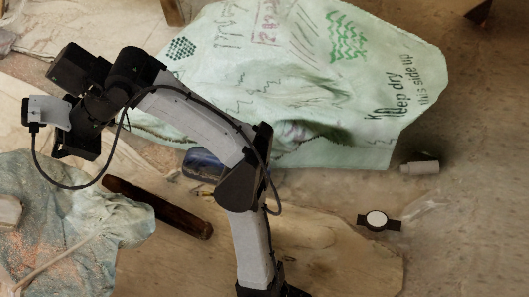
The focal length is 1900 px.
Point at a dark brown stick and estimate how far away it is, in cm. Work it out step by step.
Pixel: (175, 220)
Opposite edges: (103, 177), (212, 236)
Size in the image = sqrt((212 - 103)^2 + (236 - 177)^2) = 124 px
True size: about 23.3 cm
Depth = focal length * true size / size in the image = 1900 * 23.3 / 124 = 357.0 cm
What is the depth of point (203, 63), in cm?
351.0
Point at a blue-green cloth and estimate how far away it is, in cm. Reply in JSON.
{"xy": [81, 275], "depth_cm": 300.8}
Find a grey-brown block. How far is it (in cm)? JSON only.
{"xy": [5, 209], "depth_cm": 303.9}
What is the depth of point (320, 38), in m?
3.541
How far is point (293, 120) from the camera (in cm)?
344.0
